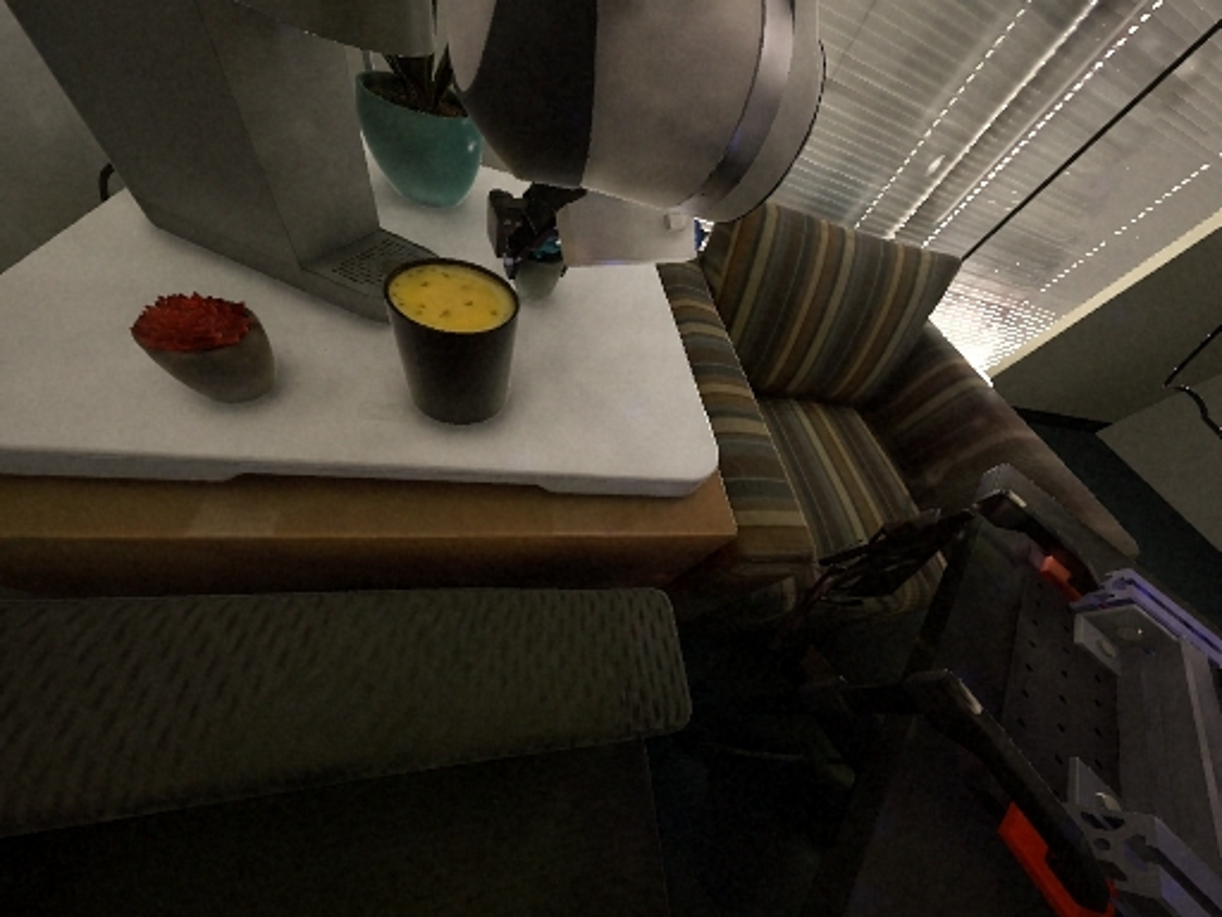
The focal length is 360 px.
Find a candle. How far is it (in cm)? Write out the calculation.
Pixel: (478, 306)
Endpoints: (451, 257), (451, 424)
Size in the image = 424 − 257 = 167 px
Real size ≈ 12.8 cm
Distance from the camera = focal length × real size ÷ size in the image = 360 × 12.8 ÷ 167 = 27.6 cm
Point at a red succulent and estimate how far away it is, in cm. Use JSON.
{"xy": [177, 335], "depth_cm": 22.4}
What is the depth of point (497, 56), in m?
0.129
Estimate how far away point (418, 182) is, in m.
0.457
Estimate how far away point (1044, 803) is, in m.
0.185
